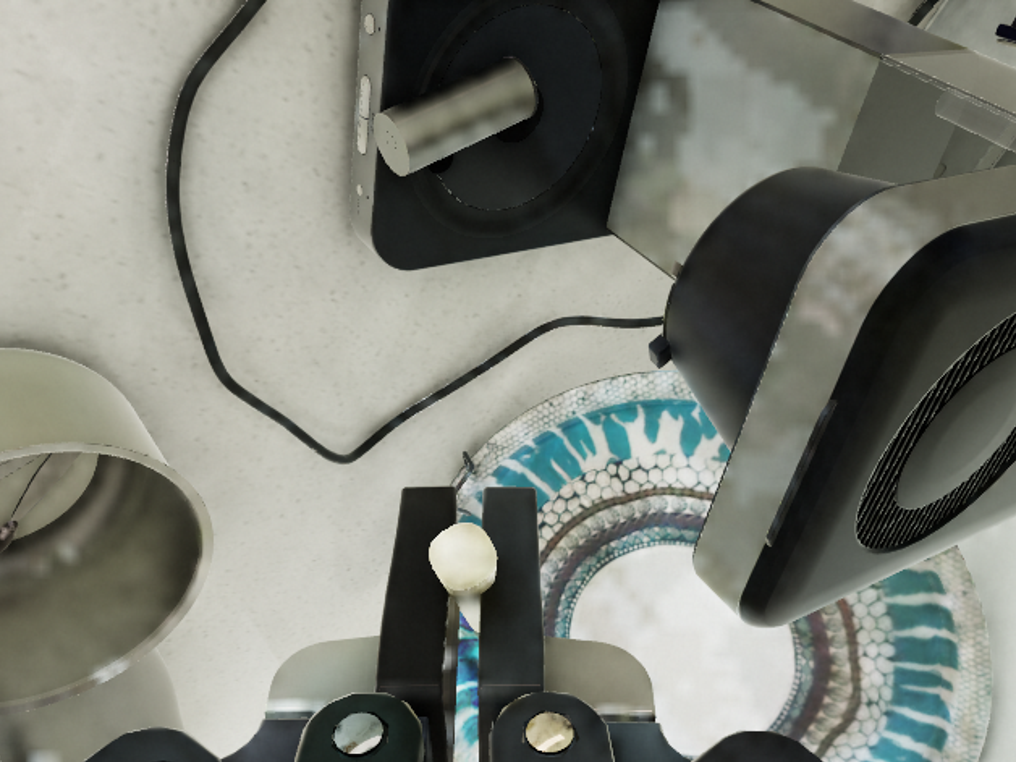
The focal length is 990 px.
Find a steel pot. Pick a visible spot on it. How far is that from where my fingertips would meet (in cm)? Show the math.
Where the fingertips would meet: pixel (469, 543), depth ≈ 13.8 cm
Steel pot: pixel (5, 615), depth ≈ 55.7 cm
Forward = object depth - fingertip depth = 55.7 - 13.8 = 41.9 cm
Right of the fingertips ≈ -27.5 cm
Down from the fingertips ≈ 7.3 cm
Straight-line distance = sqrt(forward^2 + right^2 + down^2) = sqrt(41.9^2 + (-27.5)^2 + 7.3^2) = 50.6 cm
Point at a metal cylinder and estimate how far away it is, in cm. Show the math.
Location: (492, 99)
Opposite edges: (379, 150), (533, 78)
Size in the image = sqrt((533 - 379)^2 + (150 - 78)^2) = 170 px
Actual size ≈ 8.7 cm
Distance = focal length * actual size / size in the image = 990 * 8.7 / 170 = 50.7 cm
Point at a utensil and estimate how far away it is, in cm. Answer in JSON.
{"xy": [468, 567], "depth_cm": 9.6}
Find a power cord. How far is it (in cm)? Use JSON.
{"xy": [191, 296], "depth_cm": 51.1}
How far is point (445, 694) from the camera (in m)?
0.11
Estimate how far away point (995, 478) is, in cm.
41.7
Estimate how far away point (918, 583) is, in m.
0.69
